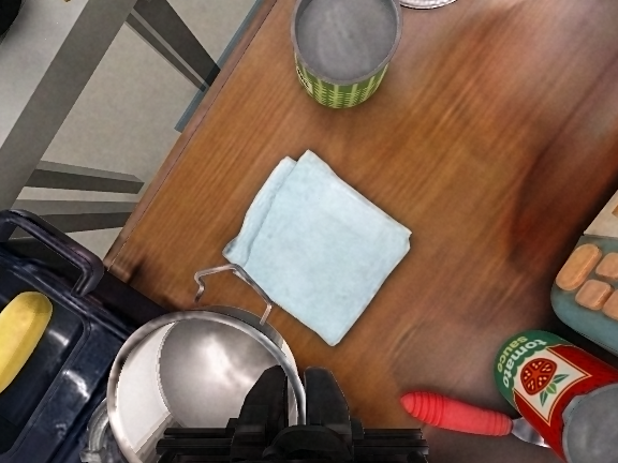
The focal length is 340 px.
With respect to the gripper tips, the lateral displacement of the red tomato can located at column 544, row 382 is 15 cm to the right.
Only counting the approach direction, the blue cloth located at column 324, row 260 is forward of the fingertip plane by 9 cm.
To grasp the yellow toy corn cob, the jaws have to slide left.
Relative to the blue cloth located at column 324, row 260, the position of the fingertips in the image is lower.
